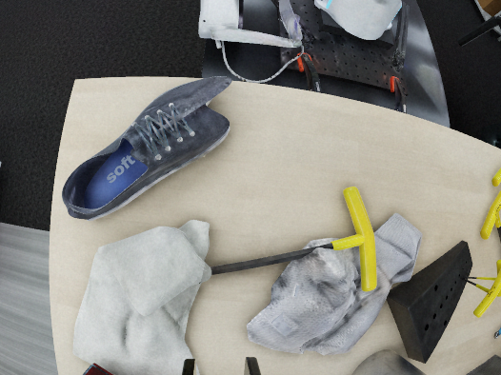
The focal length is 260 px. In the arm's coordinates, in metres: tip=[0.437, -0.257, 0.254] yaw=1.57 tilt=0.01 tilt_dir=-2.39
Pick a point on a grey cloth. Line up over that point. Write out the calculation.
Grey cloth: at (326, 314)
Spot straight below the gripper: (217, 290)
Error right in the picture ~ 0.116 m
Error up in the picture ~ -0.018 m
Picture right, in the arm's axes = (cos(yaw), sin(yaw)) = (cos(1.57), sin(1.57)) = (0.001, 1.000)
Picture up, in the arm's axes = (-sin(yaw), cos(yaw)) = (-1.000, 0.001)
Move = error right * picture right + error up * picture up = 0.116 * (0.001, 1.000) + (-0.018) * (-1.000, 0.001) = (0.018, 0.116) m
New position = tip + move = (0.437, -0.257) + (0.018, 0.116) = (0.455, -0.141) m
Length of the move = sqrt(0.018**2 + 0.116**2) = 0.117 m
Lined up to begin with (within 0.02 m)? 0.117 >= 0.02, so no
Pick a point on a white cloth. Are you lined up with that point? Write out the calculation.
White cloth: at (156, 305)
Spot straight below the gripper: (217, 290)
Error right in the picture ~ -0.054 m
Error up in the picture ~ 0.012 m (measured parallel to the ground, though from here the point appears below the landing spot)
Picture right, in the arm's axes = (cos(yaw), sin(yaw)) = (cos(1.57), sin(1.57)) = (0.001, 1.000)
Picture up, in the arm's axes = (-sin(yaw), cos(yaw)) = (-1.000, 0.001)
Move = error right * picture right + error up * picture up = -0.054 * (0.001, 1.000) + 0.012 * (-1.000, 0.001) = (-0.012, -0.054) m
New position = tip + move = (0.437, -0.257) + (-0.012, -0.054) = (0.425, -0.311) m
Length of the move = sqrt((-0.012)**2 + (-0.054)**2) = 0.055 m
Lined up (within 0.02 m)? 0.055 >= 0.02, so no
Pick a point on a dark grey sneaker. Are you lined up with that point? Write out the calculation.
Dark grey sneaker: at (185, 131)
Spot straight below the gripper: (217, 290)
Error right in the picture ~ -0.033 m
Error up in the picture ~ 0.176 m
Picture right, in the arm's axes = (cos(yaw), sin(yaw)) = (cos(1.57), sin(1.57)) = (0.001, 1.000)
Picture up, in the arm's axes = (-sin(yaw), cos(yaw)) = (-1.000, 0.001)
Move = error right * picture right + error up * picture up = -0.033 * (0.001, 1.000) + 0.176 * (-1.000, 0.001) = (-0.176, -0.033) m
New position = tip + move = (0.437, -0.257) + (-0.176, -0.033) = (0.261, -0.290) m
Length of the move = sqrt((-0.176)**2 + (-0.033)**2) = 0.179 m
Lined up (within 0.02 m)? 0.179 >= 0.02, so no
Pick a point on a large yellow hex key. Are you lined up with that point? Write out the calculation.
Large yellow hex key: at (368, 257)
Spot straight below the gripper: (217, 290)
Error right in the picture ~ 0.181 m
Error up in the picture ~ 0.037 m
Picture right, in the arm's axes = (cos(yaw), sin(yaw)) = (cos(1.57), sin(1.57)) = (0.001, 1.000)
Picture up, in the arm's axes = (-sin(yaw), cos(yaw)) = (-1.000, 0.001)
Move = error right * picture right + error up * picture up = 0.181 * (0.001, 1.000) + 0.037 * (-1.000, 0.001) = (-0.037, 0.181) m
New position = tip + move = (0.437, -0.257) + (-0.037, 0.181) = (0.400, -0.076) m
Length of the move = sqrt((-0.037)**2 + 0.181**2) = 0.185 m
Lined up (within 0.02 m)? 0.185 >= 0.02, so no
